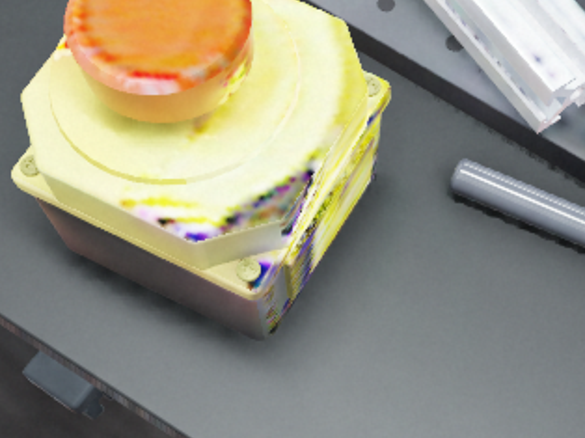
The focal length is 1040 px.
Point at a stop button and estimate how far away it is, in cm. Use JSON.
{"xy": [207, 166], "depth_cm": 24.4}
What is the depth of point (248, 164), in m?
0.247
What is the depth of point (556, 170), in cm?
33.0
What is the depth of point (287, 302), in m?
0.300
